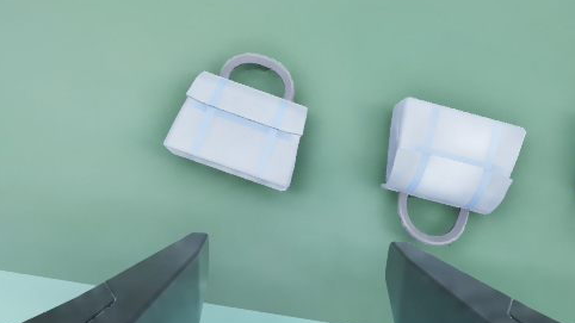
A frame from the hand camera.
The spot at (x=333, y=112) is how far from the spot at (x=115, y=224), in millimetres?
~93 millimetres
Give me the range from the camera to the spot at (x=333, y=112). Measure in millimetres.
~180 millimetres
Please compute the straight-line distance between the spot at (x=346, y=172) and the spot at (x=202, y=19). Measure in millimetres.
~82 millimetres
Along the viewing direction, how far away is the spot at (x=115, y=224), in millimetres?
~169 millimetres
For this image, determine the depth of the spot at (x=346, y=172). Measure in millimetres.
~178 millimetres
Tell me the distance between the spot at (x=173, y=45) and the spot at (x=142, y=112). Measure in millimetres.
~29 millimetres
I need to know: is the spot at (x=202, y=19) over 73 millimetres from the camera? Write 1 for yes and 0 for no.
1
